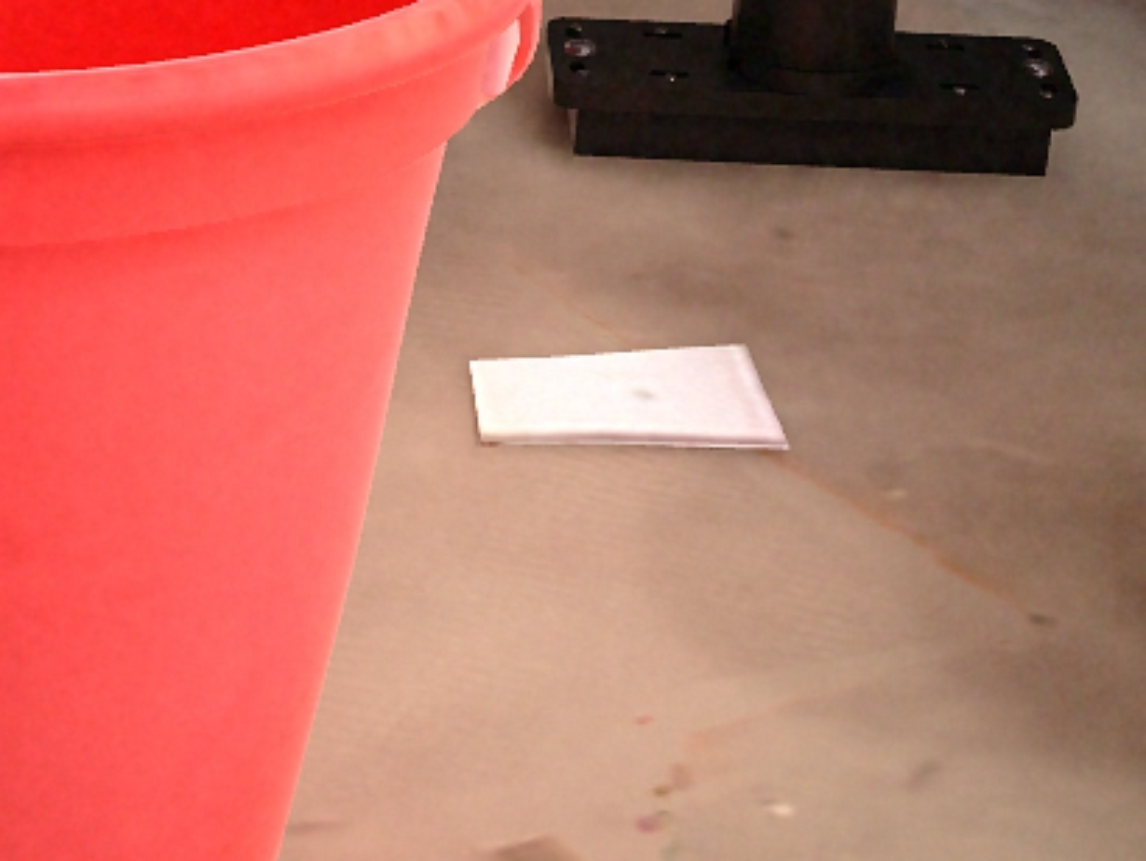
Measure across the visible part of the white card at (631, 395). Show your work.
Real span ≈ 9.9 cm
Opposite edges: (475, 394), (768, 396)
Span in the image = sqrt((768 - 475)^2 + (396 - 394)^2) = 293 px
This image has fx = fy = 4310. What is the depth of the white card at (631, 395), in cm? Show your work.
Distance from the camera = focal length * real span / span in the image = 4310 * 9.9 / 293 = 145.6 cm
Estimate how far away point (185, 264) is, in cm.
95.5
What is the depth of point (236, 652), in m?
1.047
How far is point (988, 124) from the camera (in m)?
1.626
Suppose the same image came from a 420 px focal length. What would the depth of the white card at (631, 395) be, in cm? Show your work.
Distance from the camera = focal length * real span / span in the image = 420 * 9.9 / 293 = 14.2 cm
